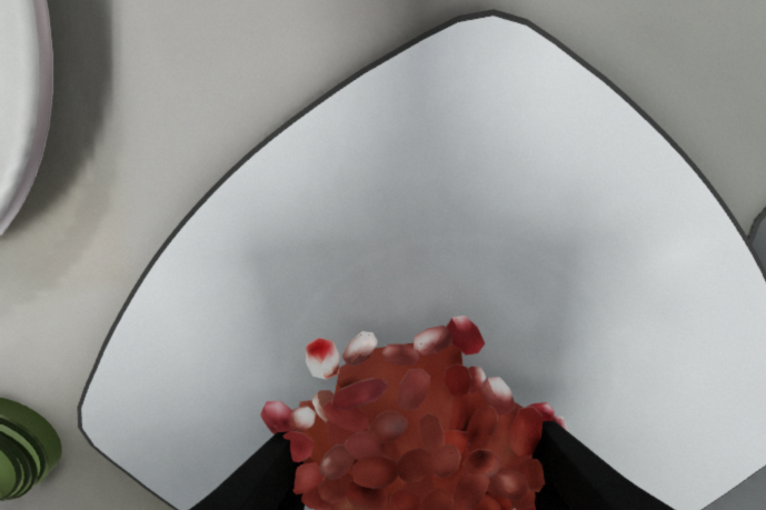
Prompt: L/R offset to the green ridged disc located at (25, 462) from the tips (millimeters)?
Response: Roughly 128 millimeters to the left.

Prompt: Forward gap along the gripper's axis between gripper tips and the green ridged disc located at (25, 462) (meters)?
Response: Estimated 0.026 meters.

